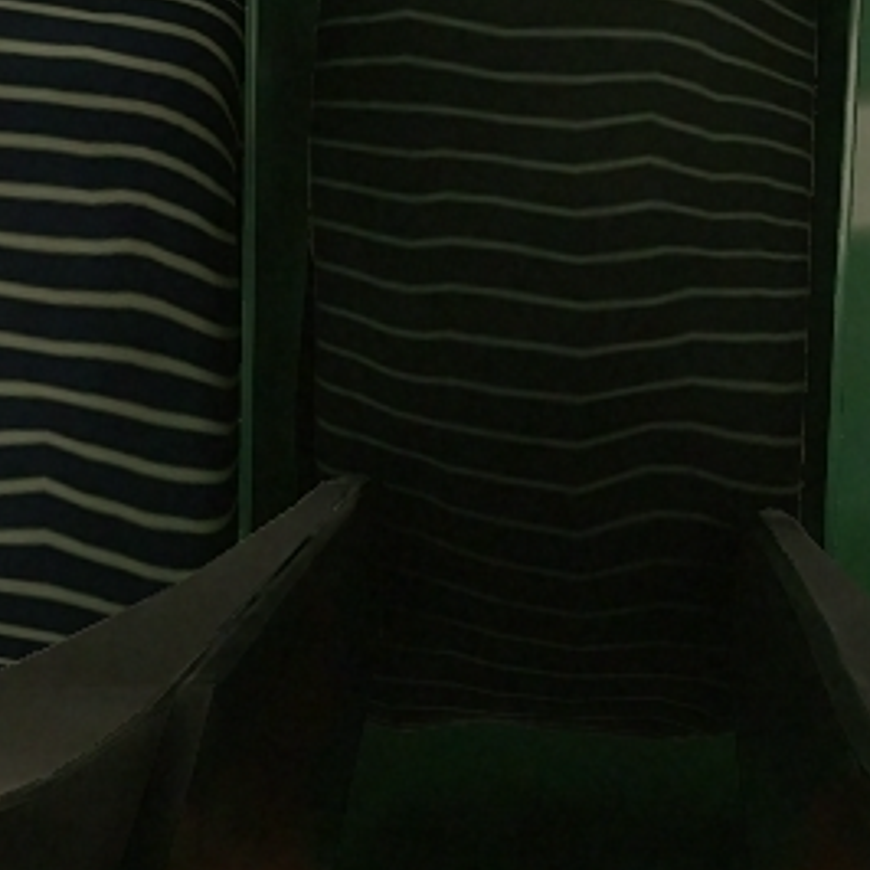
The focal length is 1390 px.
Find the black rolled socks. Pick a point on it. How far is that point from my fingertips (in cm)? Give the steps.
Where the fingertips would meet: at (556, 479), depth ≈ 14.2 cm
Black rolled socks: at (659, 83), depth ≈ 13.8 cm
Forward = object depth - fingertip depth = 13.8 - 14.2 = -0.4 cm
Right of the fingertips ≈ 1.0 cm
Down from the fingertips ≈ -4.0 cm
Distance = √(forward² + right² + down²) = √((-0.4)² + 1.0² + (-4.0)²) = 4.1 cm
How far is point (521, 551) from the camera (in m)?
0.140
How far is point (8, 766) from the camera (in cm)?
7.0
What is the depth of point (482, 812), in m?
0.164
